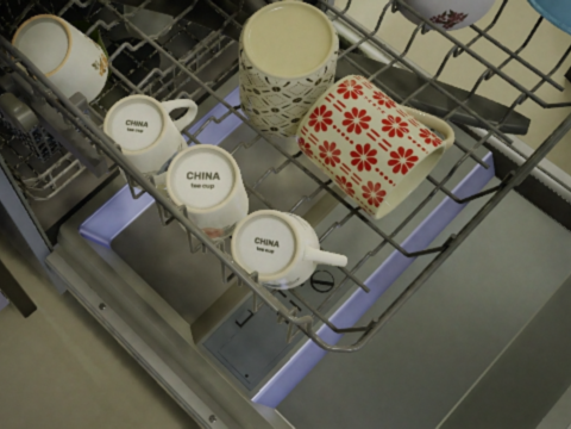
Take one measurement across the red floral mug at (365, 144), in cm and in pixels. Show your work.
Actual size ≈ 8.0 cm
Edges: (332, 180), (402, 106)
Size in the image = √((402 - 332)² + (180 - 106)²) = 102 px
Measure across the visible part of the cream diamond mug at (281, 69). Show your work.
Actual size ≈ 7.7 cm
Edges: (239, 69), (335, 69)
Size in the image = 335 - 239 = 96 px
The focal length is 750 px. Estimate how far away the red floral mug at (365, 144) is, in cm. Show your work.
Distance = focal length · actual size / size in the image = 750 · 8.0 / 102 = 58.8 cm
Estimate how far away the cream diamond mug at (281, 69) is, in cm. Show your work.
Distance = focal length · actual size / size in the image = 750 · 7.7 / 96 = 60.2 cm
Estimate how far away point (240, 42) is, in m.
0.601
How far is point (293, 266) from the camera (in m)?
0.544
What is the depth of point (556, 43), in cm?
129.8
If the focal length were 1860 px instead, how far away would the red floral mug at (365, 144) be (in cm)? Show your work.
Distance = focal length · actual size / size in the image = 1860 · 8.0 / 102 = 145.9 cm
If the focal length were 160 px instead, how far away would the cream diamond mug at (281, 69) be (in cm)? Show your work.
Distance = focal length · actual size / size in the image = 160 · 7.7 / 96 = 12.8 cm
